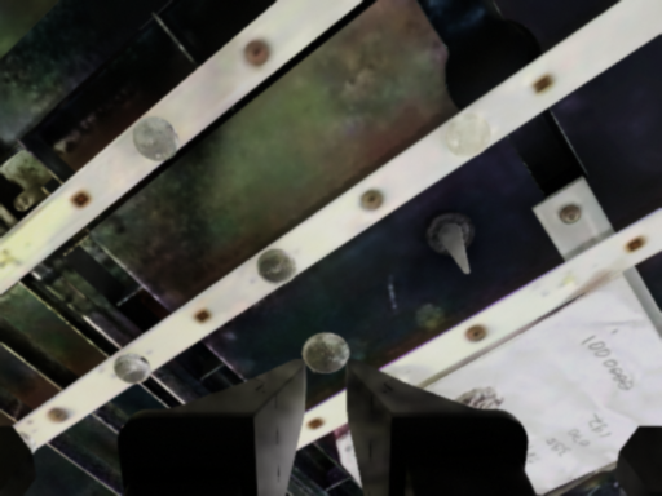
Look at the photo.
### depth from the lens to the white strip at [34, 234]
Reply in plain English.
From the viewpoint of this photo, the white strip at [34, 234] is 214 millimeters away.

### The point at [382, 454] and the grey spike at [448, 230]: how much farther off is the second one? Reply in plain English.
The camera's distance to the grey spike at [448, 230] is greater than its distance to the point at [382, 454] by 86 millimeters.

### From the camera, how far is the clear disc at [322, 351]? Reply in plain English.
The estimated depth of the clear disc at [322, 351] from the camera is 182 millimeters.

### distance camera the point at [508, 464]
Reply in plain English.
The camera is separated from the point at [508, 464] by 115 millimeters.

